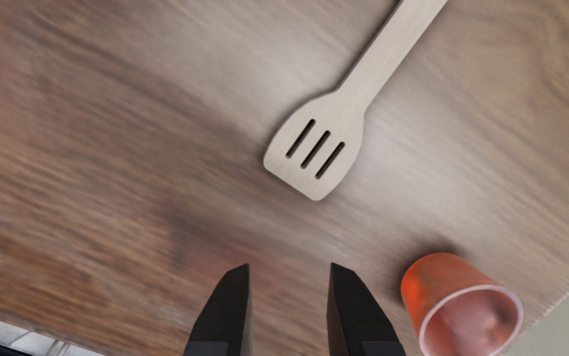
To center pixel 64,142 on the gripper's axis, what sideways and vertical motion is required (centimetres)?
left: 11.6 cm and up: 3.9 cm
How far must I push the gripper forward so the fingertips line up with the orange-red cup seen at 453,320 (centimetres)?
6.3 cm
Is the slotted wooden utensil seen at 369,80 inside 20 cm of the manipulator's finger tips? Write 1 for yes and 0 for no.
1
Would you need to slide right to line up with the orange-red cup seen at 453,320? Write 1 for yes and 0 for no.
1
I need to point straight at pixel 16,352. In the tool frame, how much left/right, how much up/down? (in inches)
left: 11.5 in and down: 8.7 in
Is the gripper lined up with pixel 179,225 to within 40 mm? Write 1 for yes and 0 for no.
0
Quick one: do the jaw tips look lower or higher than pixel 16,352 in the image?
higher
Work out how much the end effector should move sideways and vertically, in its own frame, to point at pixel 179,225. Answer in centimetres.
left: 6.4 cm and down: 1.2 cm
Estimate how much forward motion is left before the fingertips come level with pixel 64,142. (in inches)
2.5 in
